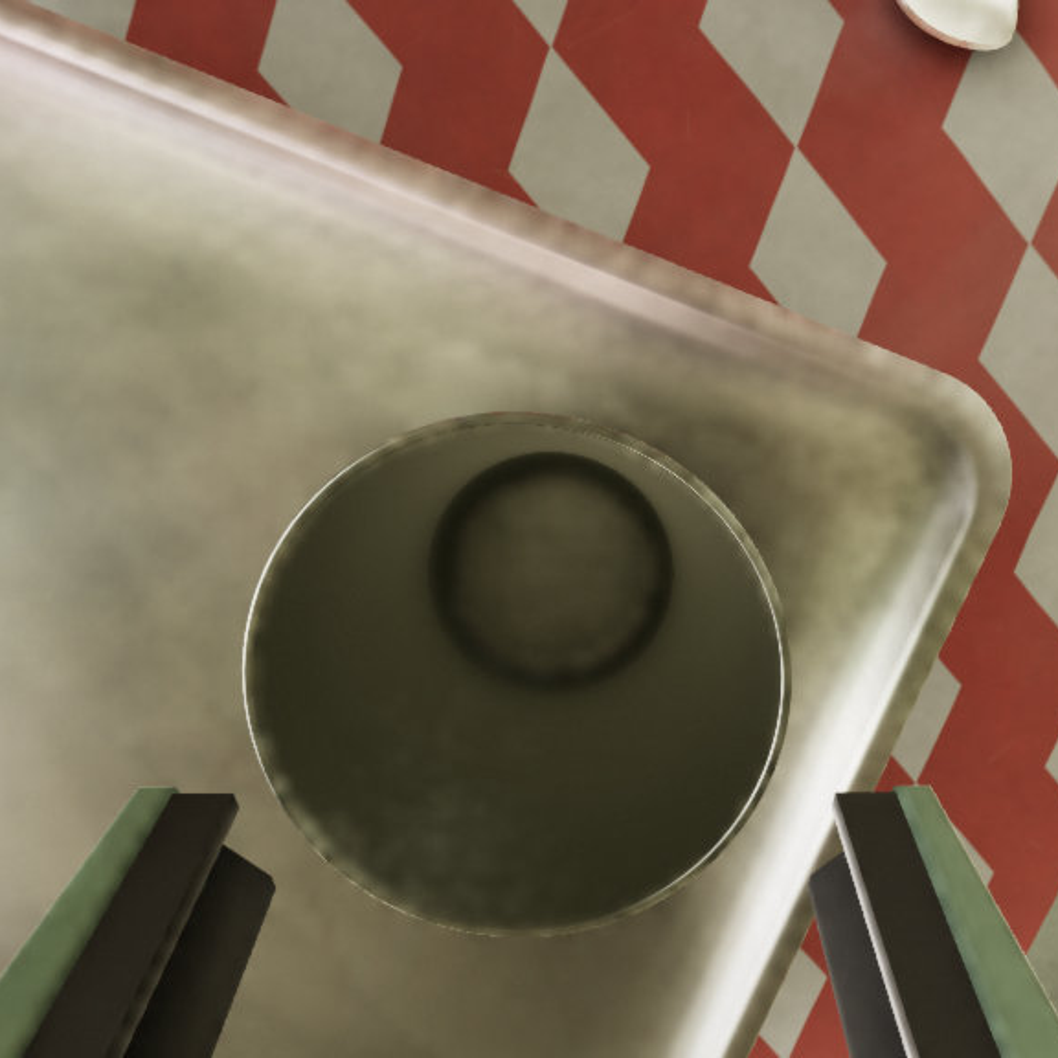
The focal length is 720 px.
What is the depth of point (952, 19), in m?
0.23
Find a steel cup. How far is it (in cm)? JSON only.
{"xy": [495, 702], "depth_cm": 14.8}
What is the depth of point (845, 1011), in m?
0.09
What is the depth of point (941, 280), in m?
0.25
